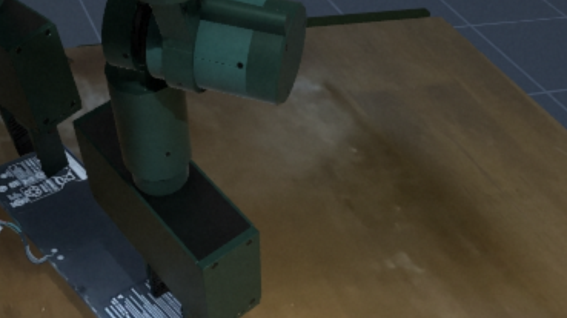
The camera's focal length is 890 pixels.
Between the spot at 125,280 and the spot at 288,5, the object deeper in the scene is the spot at 125,280.
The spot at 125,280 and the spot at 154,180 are 0.213m apart.
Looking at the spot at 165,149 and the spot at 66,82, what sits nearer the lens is the spot at 165,149.
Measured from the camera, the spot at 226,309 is 0.584m away.
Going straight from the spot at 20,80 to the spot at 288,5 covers 0.317m.
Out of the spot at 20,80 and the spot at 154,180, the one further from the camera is the spot at 20,80.
